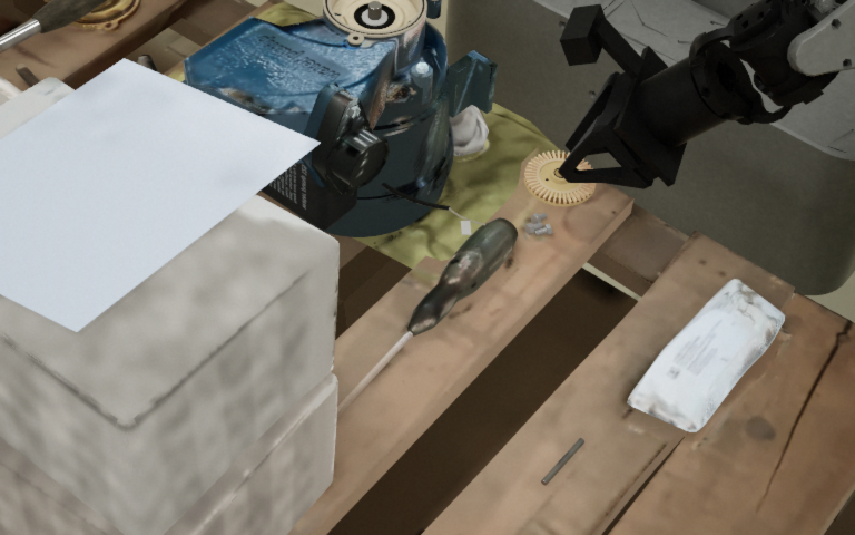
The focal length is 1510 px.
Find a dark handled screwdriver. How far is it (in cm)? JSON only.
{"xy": [454, 276], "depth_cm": 115.3}
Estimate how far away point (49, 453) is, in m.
0.87
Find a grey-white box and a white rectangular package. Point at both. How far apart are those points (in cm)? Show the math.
Grey-white box: at (197, 372), depth ≈ 80.8 cm
White rectangular package: at (710, 370), depth ≈ 110.4 cm
Gap in the image plane ≈ 33.0 cm
Depth gap = 110.4 − 80.8 = 29.6 cm
Distance = √(gap in the image plane² + depth gap²) = √(33.0² + 29.6²) = 44.3 cm
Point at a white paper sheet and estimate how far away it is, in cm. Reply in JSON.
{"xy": [70, 242], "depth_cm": 85.2}
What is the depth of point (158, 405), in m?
0.79
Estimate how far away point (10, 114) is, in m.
0.92
